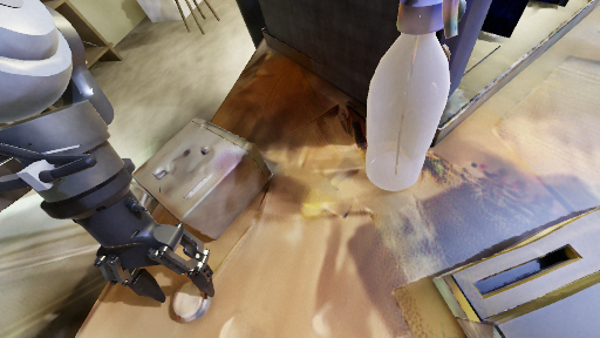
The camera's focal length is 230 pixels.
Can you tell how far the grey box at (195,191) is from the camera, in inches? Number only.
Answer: 13
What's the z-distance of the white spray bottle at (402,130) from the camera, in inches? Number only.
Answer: 9
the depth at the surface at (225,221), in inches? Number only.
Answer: 15
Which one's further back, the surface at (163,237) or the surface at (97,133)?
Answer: surface at (163,237)
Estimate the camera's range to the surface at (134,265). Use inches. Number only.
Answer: 10
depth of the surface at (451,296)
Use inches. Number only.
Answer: 10
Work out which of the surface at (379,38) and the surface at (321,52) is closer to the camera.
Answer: surface at (379,38)
